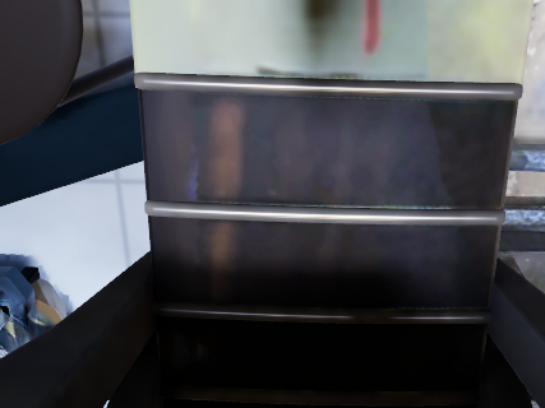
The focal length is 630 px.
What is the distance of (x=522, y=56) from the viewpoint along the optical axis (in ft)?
0.259

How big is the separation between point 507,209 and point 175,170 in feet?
0.449

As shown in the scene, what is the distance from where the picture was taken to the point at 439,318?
95 millimetres

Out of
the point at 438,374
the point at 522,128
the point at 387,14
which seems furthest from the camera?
the point at 522,128

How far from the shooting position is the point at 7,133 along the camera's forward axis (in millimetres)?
679

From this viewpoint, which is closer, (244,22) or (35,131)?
(244,22)

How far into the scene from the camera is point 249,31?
0.080m

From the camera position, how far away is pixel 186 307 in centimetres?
9.8

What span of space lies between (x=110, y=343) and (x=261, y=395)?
0.031m

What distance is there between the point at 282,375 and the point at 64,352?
0.039 metres

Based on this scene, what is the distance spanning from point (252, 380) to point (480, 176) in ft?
0.162

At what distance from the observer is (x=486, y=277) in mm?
93

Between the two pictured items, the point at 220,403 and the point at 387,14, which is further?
the point at 220,403

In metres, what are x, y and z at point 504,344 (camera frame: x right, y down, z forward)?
(0.034, 0.021, 0.089)

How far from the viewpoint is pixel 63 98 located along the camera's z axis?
0.690m

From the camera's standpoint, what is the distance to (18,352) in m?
0.076

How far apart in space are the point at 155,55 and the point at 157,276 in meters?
0.034

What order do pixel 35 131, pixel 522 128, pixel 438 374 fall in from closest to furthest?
pixel 438 374
pixel 522 128
pixel 35 131

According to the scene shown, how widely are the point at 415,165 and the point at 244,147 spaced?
24mm

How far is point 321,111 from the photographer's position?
8.3 centimetres

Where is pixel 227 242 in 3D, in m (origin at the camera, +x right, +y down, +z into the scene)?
(-0.006, 0.006, 0.093)

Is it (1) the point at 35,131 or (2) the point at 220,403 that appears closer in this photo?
(2) the point at 220,403

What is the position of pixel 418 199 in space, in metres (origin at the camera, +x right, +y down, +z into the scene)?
(0.021, -0.001, 0.088)
